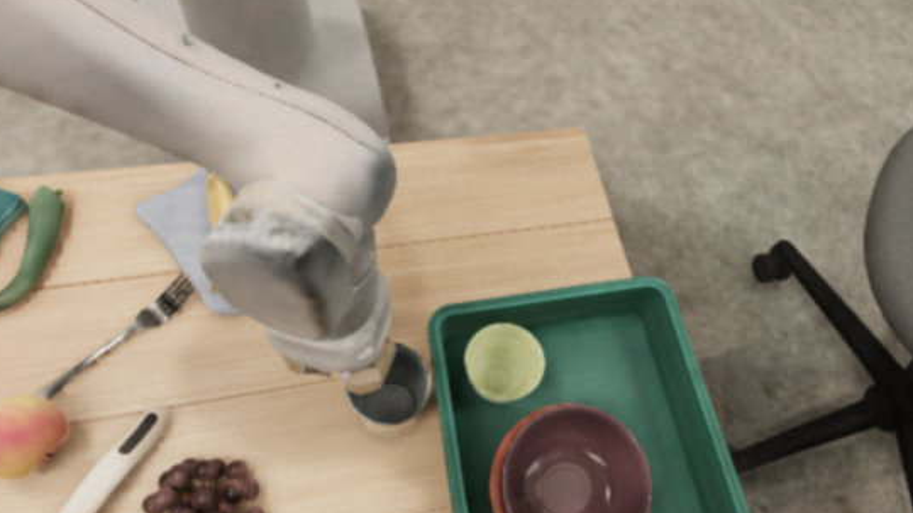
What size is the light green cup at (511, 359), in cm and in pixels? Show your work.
Real span ≈ 8.4 cm
Edges: (469, 376), (541, 347)
Apparent span = √((541 - 469)² + (376 - 347)²) = 78 px
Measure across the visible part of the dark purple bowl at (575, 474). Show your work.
Real span ≈ 14.4 cm
Edges: (501, 485), (651, 485)
Apparent span = 651 - 501 = 150 px
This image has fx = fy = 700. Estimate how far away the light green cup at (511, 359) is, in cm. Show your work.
Distance from the camera = focal length · real span / apparent span = 700 · 8.4 / 78 = 75.4 cm
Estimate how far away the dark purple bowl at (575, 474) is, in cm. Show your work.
Distance from the camera = focal length · real span / apparent span = 700 · 14.4 / 150 = 67.2 cm
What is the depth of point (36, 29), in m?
0.34
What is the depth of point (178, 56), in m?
0.38
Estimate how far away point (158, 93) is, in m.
0.37
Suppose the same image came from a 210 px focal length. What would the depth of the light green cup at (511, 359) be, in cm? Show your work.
Distance from the camera = focal length · real span / apparent span = 210 · 8.4 / 78 = 22.6 cm
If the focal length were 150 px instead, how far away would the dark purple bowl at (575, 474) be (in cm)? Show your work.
Distance from the camera = focal length · real span / apparent span = 150 · 14.4 / 150 = 14.4 cm
